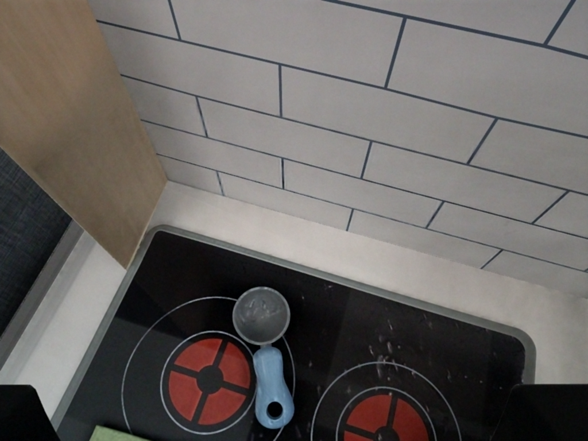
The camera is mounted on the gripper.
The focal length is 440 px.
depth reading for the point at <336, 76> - 19.6 centimeters
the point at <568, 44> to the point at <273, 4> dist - 10.9 centimeters
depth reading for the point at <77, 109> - 21.8 centimeters
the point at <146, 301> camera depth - 29.8 centimeters
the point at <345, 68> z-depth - 19.1 centimeters
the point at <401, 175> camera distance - 24.7 centimeters
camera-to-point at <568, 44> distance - 15.1 centimeters
